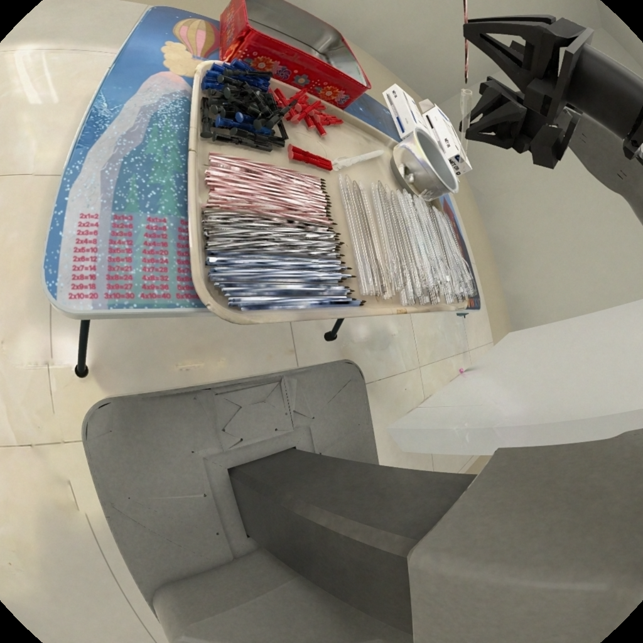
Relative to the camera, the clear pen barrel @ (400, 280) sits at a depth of 28.8 cm.
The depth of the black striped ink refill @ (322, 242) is 23.7 cm.
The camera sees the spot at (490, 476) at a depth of 17.8 cm.
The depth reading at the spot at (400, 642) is 17.4 cm.
